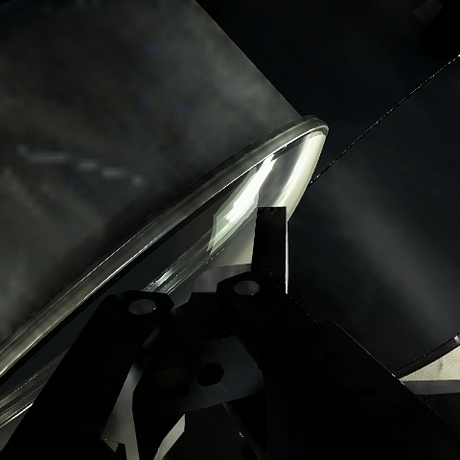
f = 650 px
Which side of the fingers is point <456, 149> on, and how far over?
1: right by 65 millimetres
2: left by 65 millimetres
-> 1
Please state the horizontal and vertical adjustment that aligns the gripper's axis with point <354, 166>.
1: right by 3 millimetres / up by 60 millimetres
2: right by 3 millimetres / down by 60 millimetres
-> 2
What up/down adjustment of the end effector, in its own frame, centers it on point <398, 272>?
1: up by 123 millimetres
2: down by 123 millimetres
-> 2
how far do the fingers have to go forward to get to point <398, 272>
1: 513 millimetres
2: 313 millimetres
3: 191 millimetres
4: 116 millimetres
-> 3
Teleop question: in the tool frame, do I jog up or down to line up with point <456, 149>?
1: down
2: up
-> 1
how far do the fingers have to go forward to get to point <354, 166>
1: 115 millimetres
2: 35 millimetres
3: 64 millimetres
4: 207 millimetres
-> 4
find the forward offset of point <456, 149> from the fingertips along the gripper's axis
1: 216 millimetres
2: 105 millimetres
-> 1
